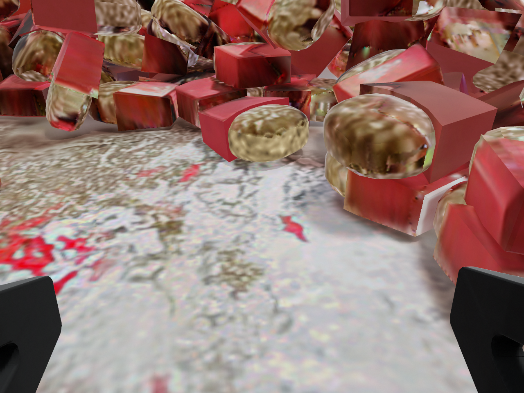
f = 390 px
In the wrist camera image, what side-to-side and up-down translation aligns the tool tip with the ornament at (371,119)?
Answer: 63 mm to the right and 16 mm up to line up with the ornament at (371,119).
relative position of the spot at pixel (491,139) wrt fingertips in gripper coords
Answer: 111 mm to the right, 13 mm up and 110 mm forward from the fingertips.
How far do the fingertips need to slide left or right to match up with the spot at pixel (102,3)?
Answer: For the spot at pixel (102,3): 136 mm to the left.
Determine whether the spot at pixel (409,181) is within 360 mm of the end-effector fingertips.
Answer: Yes
Operator here: in the gripper camera, should I jog up or down to aim at the spot at pixel (102,3)?
Answer: That's a move up.
